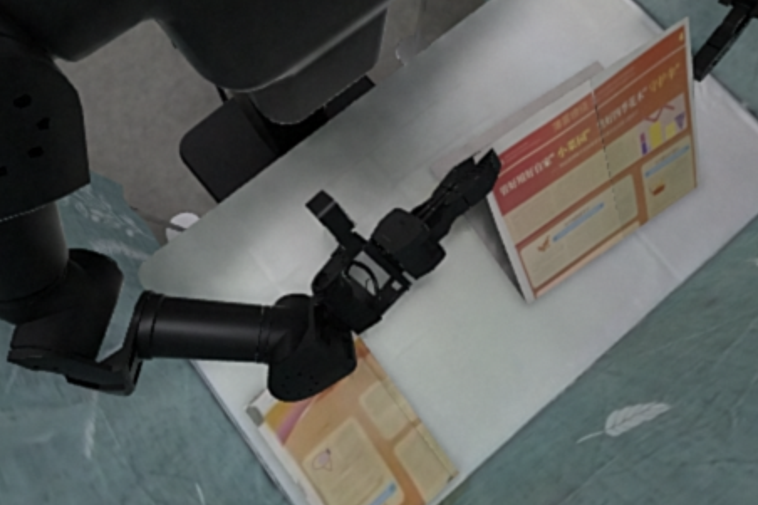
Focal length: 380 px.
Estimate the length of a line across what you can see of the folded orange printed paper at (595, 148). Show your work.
True size ~ 27.0 cm
Edges: (554, 87), (645, 223)
Size in the image = sqrt((645 - 554)**2 + (223 - 87)**2) = 164 px
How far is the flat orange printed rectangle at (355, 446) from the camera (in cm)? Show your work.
True size ~ 18.0 cm
Edges: (300, 488), (402, 411)
Size in the image = sqrt((402 - 300)**2 + (488 - 411)**2) = 128 px
Depth = focal length * true size / size in the image = 380 * 18.0 / 128 = 53.4 cm
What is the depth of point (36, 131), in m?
0.19
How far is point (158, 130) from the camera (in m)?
1.45
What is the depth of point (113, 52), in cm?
150.5
